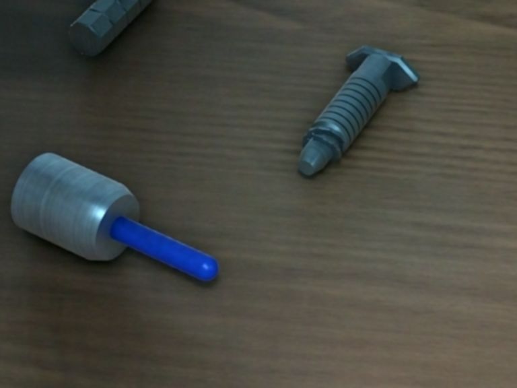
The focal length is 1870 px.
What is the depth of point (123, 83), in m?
0.508
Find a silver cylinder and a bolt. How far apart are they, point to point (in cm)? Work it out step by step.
Silver cylinder: pixel (46, 204), depth ≈ 44.7 cm
Bolt: pixel (343, 124), depth ≈ 47.7 cm
Gap across the image ≈ 7.4 cm
Depth gap = 47.7 - 44.7 = 3.0 cm
Straight-line distance = sqrt(gap across the image^2 + depth gap^2) = sqrt(7.4^2 + 3.0^2) = 8.0 cm
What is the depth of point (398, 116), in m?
0.495
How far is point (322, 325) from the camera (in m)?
0.439
